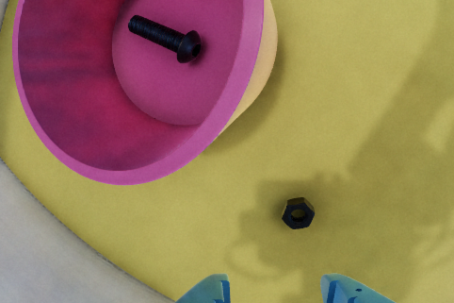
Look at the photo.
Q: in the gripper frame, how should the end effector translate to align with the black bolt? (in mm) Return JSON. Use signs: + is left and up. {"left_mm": 34, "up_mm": 77}
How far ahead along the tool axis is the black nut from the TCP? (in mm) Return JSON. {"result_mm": 42}
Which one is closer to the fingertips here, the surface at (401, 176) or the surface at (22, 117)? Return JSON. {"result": "surface at (401, 176)"}
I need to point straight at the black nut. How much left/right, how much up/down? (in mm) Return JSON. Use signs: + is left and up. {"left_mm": -16, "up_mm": 3}
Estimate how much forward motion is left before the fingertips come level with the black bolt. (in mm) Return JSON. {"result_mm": 23}
